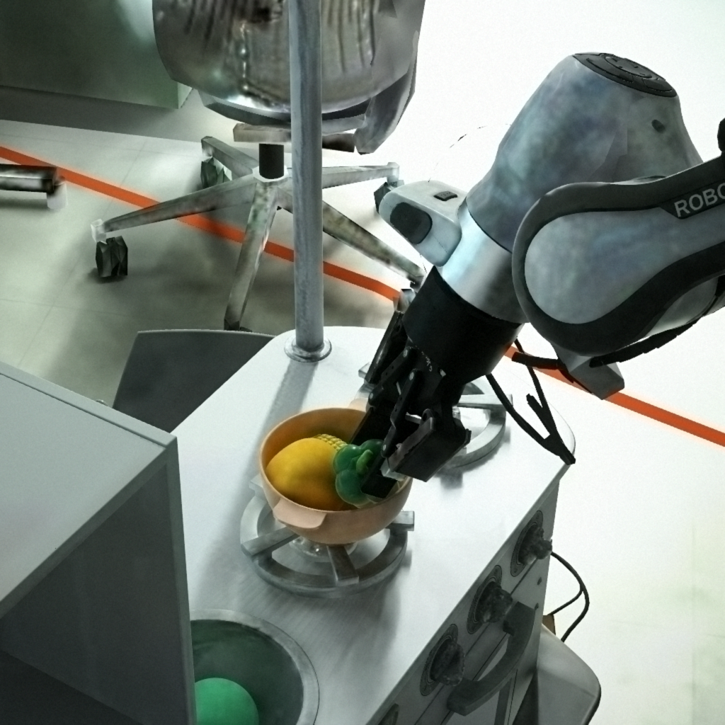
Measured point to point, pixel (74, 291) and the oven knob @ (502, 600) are 192.4 cm apart.
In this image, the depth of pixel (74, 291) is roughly 300.9 cm.
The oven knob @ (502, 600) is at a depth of 123.3 cm.
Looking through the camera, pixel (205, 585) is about 118.6 cm away.
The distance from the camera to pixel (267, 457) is 120.0 cm.
